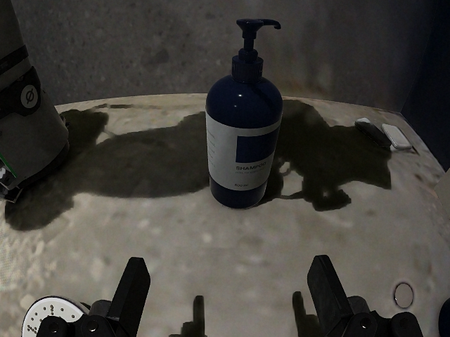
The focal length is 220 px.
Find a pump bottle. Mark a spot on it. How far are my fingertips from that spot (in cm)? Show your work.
Where the fingertips would meet: at (228, 252), depth ≈ 11.4 cm
Pump bottle: at (240, 161), depth ≈ 19.9 cm
Forward = object depth - fingertip depth = 19.9 - 11.4 = 8.5 cm
Right of the fingertips ≈ 1.2 cm
Down from the fingertips ≈ -5.3 cm
Total distance = √(forward² + right² + down²) = √(8.5² + 1.2² + (-5.3)²) = 10.1 cm
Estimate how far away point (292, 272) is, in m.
0.204
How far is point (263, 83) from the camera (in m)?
0.173
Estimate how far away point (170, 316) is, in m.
0.171
